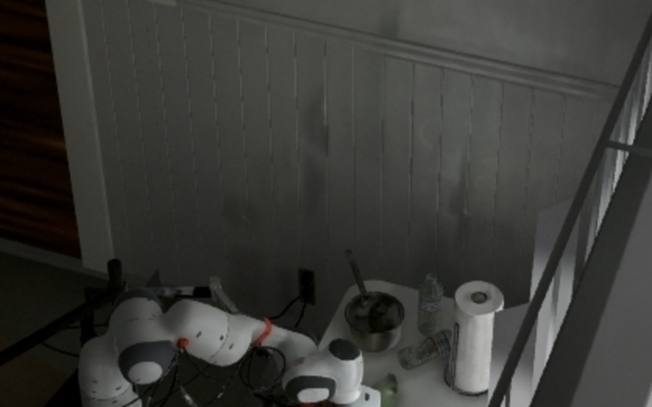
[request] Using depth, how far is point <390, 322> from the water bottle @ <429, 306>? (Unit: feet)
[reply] 0.5
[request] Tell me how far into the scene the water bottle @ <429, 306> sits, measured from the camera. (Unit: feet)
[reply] 15.0
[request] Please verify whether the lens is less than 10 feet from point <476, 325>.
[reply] nope
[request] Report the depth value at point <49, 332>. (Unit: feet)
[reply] 13.1
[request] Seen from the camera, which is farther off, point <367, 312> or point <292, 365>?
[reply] point <367, 312>
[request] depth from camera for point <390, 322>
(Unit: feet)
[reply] 15.3
